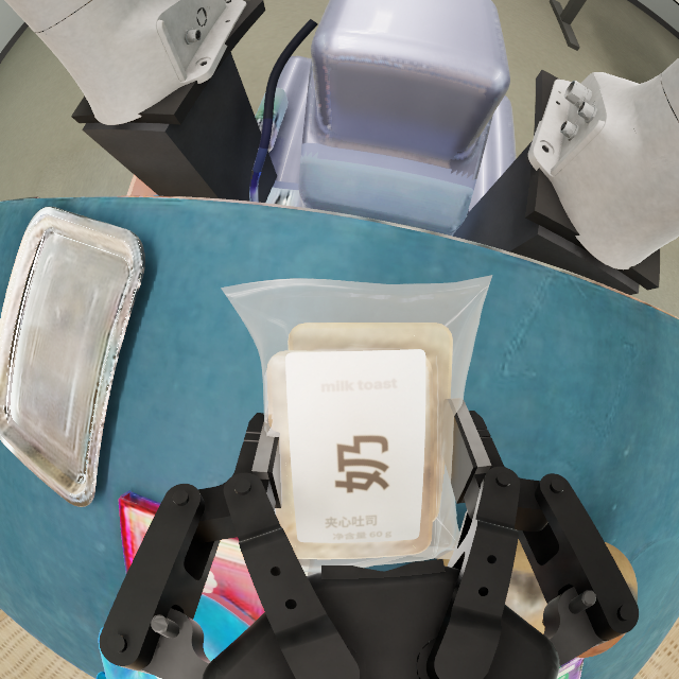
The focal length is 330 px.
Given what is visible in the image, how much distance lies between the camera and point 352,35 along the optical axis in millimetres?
222

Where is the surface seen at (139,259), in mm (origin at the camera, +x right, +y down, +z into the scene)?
(-157, -63, 225)

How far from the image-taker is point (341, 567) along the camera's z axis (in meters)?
0.069

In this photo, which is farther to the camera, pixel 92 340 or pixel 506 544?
pixel 92 340

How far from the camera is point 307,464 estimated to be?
0.107m

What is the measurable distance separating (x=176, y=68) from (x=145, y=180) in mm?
236

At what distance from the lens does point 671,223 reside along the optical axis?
146 mm

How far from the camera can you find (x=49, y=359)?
0.788 feet

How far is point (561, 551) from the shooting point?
0.067 meters

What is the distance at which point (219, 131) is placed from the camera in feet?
1.118

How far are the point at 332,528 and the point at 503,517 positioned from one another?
5.9 cm

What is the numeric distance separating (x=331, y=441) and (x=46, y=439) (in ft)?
1.091

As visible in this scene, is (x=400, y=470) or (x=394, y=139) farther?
(x=394, y=139)

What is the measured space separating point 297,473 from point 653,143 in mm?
279

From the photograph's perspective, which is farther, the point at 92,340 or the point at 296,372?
the point at 92,340

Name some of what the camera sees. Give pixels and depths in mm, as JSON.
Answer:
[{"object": "silver tray", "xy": [84, 275], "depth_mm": 242}, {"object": "bagged bread", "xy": [364, 383], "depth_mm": 108}]

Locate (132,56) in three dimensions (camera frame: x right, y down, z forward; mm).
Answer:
(-180, -246, 174)

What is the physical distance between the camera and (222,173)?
0.397m
